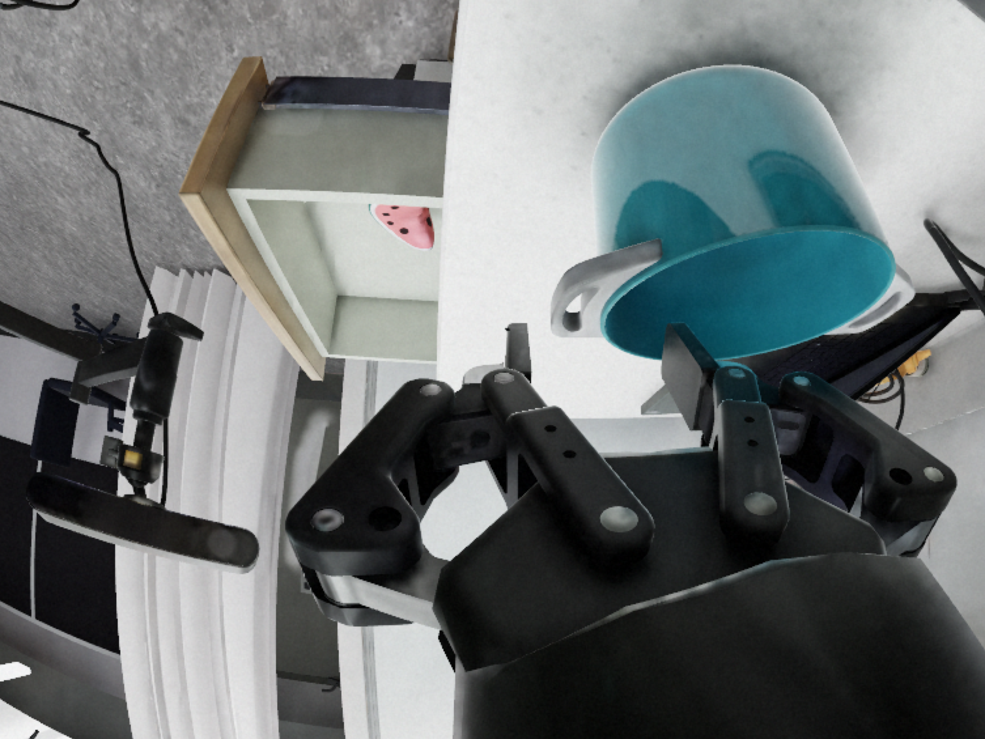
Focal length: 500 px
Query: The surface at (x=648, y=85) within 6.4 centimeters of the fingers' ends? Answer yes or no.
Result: no
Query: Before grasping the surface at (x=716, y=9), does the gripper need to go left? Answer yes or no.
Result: no
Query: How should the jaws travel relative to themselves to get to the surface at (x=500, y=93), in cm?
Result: 3.4 to the left / 8.7 up / 3.8 forward
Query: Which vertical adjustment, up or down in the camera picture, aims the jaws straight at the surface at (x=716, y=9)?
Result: up
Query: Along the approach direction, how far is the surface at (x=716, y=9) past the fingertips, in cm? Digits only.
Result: 0.7
